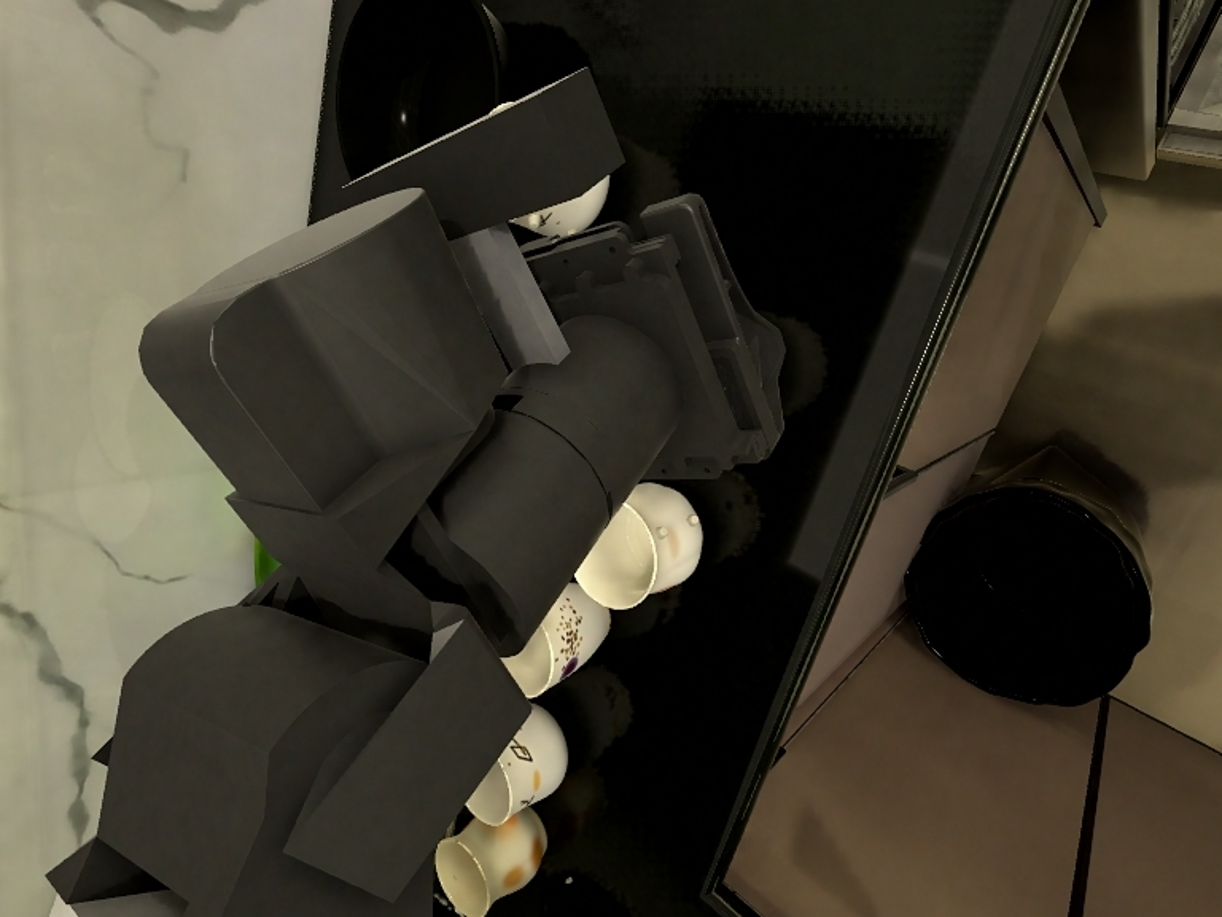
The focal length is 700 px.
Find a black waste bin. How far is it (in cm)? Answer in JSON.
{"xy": [1065, 545], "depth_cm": 104.9}
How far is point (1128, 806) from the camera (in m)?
0.781
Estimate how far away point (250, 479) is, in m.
0.157
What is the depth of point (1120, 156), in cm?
84.7
